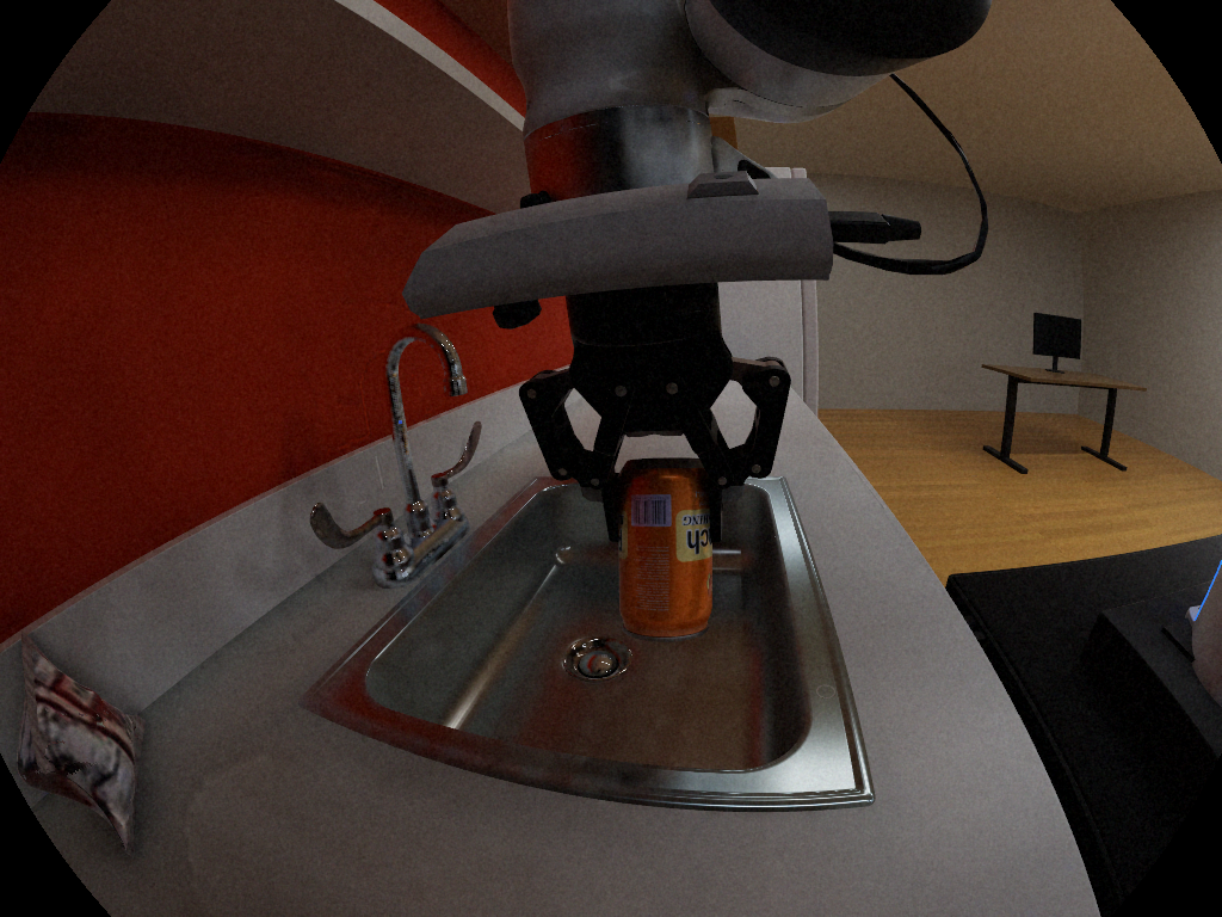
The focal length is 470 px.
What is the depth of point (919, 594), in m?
0.317
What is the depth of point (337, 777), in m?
0.192
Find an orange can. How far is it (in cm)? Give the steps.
Pixel: (673, 585)
Edge pixels: (665, 457), (665, 642)
Apparent size = 642 - 457 = 185 px
Physical size: about 10.3 cm
Depth = focal length * physical size / apparent size = 470 * 10.3 / 185 = 26.2 cm
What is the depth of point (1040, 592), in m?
0.334
